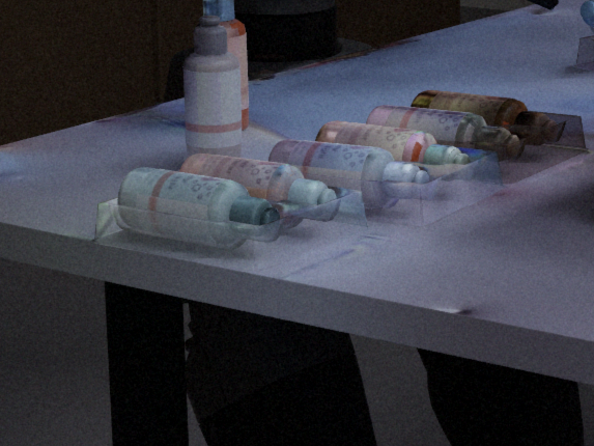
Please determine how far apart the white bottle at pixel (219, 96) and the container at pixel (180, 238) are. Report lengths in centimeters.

16 cm

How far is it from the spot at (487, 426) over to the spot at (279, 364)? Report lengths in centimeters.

26 cm

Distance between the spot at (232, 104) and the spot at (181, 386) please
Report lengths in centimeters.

15 cm

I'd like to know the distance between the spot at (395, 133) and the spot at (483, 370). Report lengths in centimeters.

57 cm

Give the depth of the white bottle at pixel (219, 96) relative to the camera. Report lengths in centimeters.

117 cm

